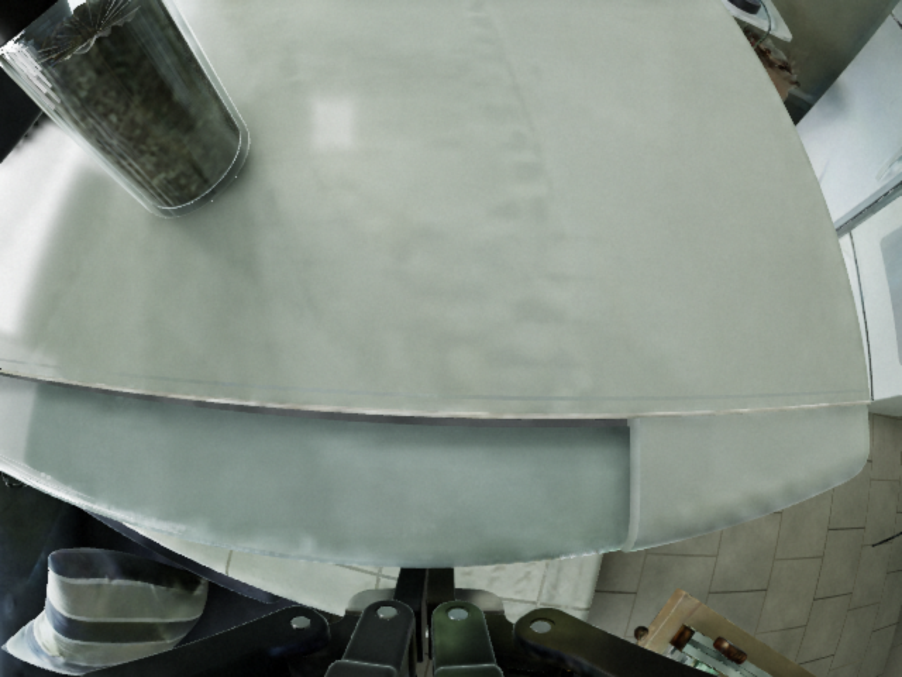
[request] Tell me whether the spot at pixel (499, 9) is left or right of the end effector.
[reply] right
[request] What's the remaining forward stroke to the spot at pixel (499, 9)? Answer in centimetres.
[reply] approx. 1.4 cm
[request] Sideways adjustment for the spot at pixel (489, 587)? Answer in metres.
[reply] right by 0.043 m
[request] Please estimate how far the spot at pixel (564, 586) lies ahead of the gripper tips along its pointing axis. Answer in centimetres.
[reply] approx. 22.2 cm
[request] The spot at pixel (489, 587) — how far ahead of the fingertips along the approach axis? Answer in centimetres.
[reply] approx. 22.5 cm
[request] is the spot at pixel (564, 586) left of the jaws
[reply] no
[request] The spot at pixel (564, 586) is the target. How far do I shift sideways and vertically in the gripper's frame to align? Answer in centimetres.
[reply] right by 11.4 cm / down by 16.7 cm
